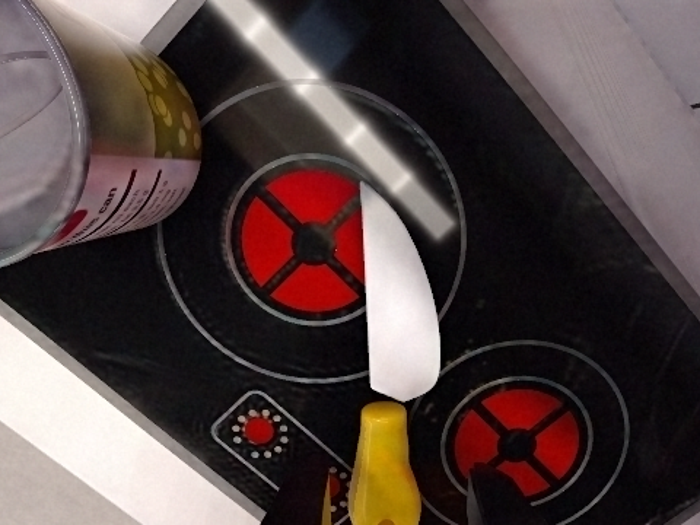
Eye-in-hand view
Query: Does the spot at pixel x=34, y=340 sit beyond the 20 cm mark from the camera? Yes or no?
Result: no
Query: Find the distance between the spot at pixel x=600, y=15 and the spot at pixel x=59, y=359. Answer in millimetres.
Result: 225
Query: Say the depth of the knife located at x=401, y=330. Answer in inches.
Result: 5.4
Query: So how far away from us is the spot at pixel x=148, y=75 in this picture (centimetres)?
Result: 11.0
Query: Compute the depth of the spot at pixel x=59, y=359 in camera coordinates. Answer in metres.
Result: 0.157
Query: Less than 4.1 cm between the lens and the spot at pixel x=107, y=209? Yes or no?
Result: no
